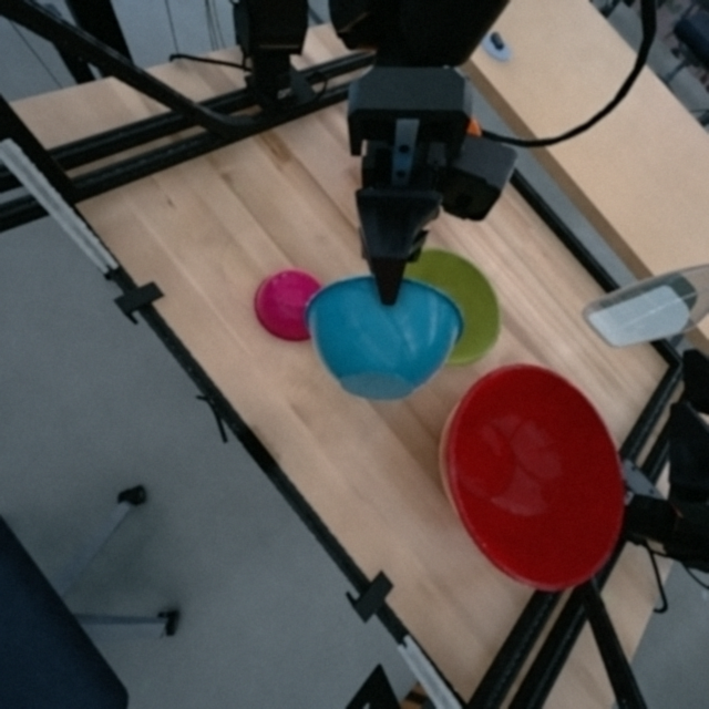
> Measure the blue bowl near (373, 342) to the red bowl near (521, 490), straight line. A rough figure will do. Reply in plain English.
Between the blue bowl near (373, 342) and the red bowl near (521, 490), the distance is 0.39 meters.
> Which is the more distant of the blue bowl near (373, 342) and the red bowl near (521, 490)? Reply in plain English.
Ranking the blue bowl near (373, 342) and the red bowl near (521, 490) by depth, the farther comes out as the red bowl.
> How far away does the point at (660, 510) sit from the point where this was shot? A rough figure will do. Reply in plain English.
The depth at the point at (660, 510) is 0.41 meters.
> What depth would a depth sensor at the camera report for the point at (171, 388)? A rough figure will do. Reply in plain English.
The estimated depth of the point at (171, 388) from the camera is 1.15 meters.
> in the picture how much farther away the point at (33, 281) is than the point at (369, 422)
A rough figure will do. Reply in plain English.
Along the optical axis, the point at (33, 281) is offset behind the point at (369, 422) by 0.70 meters.
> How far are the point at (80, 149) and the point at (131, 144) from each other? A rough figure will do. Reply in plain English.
Straight-line distance, the point at (80, 149) to the point at (131, 144): 0.06 meters.
